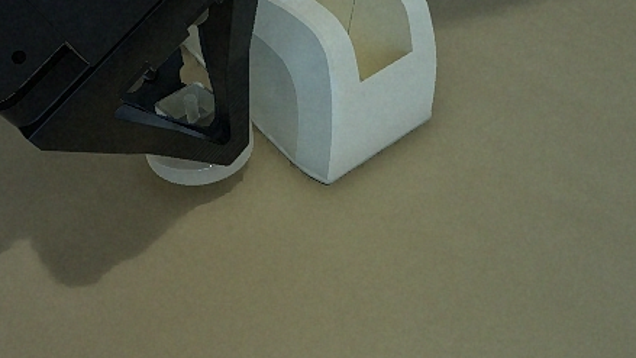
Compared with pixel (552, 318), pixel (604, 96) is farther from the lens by 49 mm.
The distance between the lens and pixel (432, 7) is 254 mm.
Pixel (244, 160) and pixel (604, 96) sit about 142 mm from each other.
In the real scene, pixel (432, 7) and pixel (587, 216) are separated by 106 mm, point to point.
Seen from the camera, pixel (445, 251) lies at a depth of 195 mm.
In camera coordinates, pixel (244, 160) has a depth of 193 mm.
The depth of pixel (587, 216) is 207 mm.
